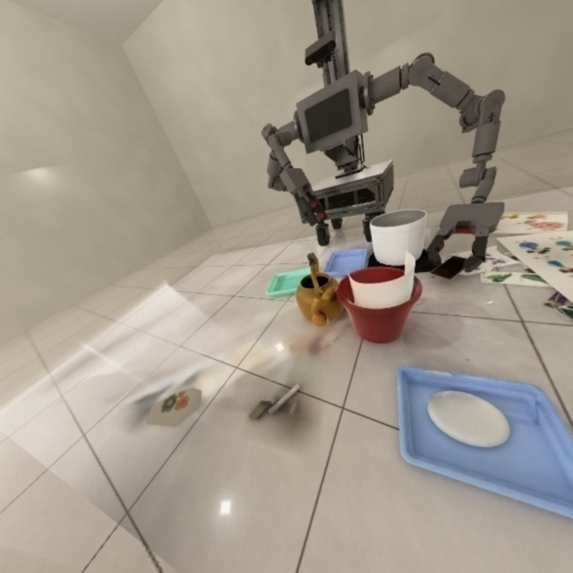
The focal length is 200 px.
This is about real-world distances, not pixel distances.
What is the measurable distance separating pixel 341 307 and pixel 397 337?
22.7 centimetres

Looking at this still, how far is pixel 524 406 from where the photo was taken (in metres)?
0.417

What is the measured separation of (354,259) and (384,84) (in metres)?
0.815

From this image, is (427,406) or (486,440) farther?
(427,406)

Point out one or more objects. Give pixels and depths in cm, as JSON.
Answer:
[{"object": "butterfly decal sheet", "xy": [491, 260], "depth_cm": 81.6}, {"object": "floral print sheet", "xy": [523, 218], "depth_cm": 99.5}, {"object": "blue tray", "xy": [523, 458], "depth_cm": 35.9}, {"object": "red bucket", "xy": [372, 330], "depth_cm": 61.0}, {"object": "white pot", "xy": [397, 237], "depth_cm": 89.0}, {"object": "black phone", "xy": [453, 269], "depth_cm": 78.2}]

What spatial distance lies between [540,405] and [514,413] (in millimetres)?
46

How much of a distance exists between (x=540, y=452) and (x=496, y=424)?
2.56 inches

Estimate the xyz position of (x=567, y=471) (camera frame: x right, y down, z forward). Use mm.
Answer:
(471, 310, 328)

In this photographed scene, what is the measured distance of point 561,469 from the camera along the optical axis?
0.336 metres

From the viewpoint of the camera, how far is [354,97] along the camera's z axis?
0.938 m

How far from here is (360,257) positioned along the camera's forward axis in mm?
1173

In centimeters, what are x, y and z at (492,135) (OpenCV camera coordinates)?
(83.4, -61.0, 79.0)

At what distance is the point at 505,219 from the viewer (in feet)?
3.407

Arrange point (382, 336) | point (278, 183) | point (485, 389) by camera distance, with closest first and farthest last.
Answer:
point (485, 389)
point (382, 336)
point (278, 183)

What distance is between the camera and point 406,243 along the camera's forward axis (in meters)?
0.896

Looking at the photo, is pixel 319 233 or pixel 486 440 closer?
pixel 486 440

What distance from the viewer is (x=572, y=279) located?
0.628 m

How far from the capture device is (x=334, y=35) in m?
0.879
